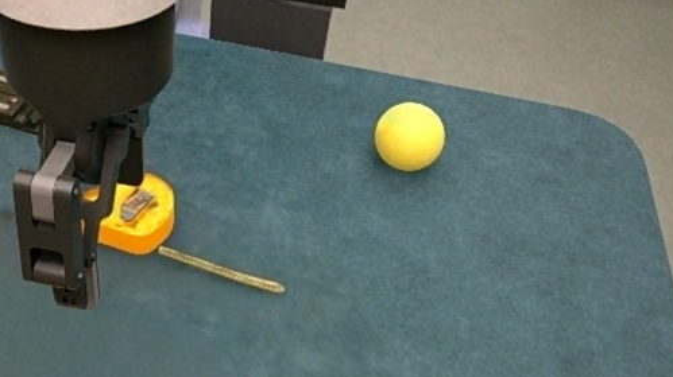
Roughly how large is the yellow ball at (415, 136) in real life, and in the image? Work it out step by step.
True span ≈ 5.9 cm
Endpoints: (374, 136), (443, 136)
Apparent span = 443 - 374 = 69 px
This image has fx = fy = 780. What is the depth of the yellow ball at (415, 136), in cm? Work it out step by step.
Distance from the camera = focal length × true span / apparent span = 780 × 5.9 / 69 = 66.7 cm
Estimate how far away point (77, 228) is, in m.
0.329
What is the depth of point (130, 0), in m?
0.282
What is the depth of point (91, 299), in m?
0.391
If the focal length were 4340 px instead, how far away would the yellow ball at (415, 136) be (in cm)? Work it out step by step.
Distance from the camera = focal length × true span / apparent span = 4340 × 5.9 / 69 = 371.1 cm
